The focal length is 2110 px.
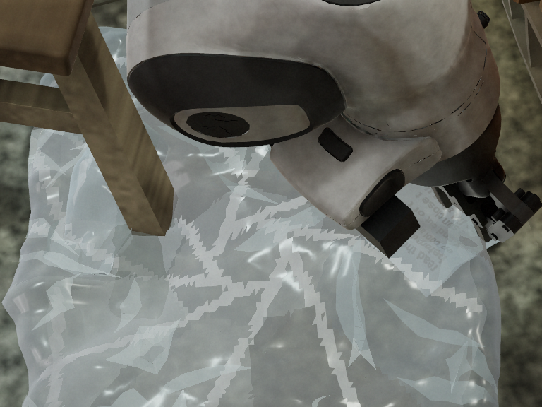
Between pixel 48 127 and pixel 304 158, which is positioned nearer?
pixel 304 158

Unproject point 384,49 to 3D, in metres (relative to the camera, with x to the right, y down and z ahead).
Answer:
(0.055, -0.075, 1.027)

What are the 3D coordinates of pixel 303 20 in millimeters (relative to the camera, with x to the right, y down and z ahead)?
(15, -88, 1017)

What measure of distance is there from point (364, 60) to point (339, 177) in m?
0.109

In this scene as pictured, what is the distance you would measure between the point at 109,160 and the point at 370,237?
0.875ft

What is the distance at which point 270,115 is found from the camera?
106.5 cm

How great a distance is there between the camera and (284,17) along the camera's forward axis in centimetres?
102.2

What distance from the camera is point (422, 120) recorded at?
1.099m

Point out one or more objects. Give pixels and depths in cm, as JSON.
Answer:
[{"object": "small wooden stool", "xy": [127, 161], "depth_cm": 135.7}]

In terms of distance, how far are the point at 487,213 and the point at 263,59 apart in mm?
267

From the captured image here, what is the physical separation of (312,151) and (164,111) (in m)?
0.102

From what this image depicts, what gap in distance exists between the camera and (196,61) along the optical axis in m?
1.048

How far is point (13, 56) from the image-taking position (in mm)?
1251

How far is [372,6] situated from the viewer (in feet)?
3.282

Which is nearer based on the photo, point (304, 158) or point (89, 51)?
point (304, 158)

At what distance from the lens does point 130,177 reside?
1.368m

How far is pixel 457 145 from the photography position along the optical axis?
113.7 cm

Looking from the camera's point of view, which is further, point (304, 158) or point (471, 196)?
point (471, 196)
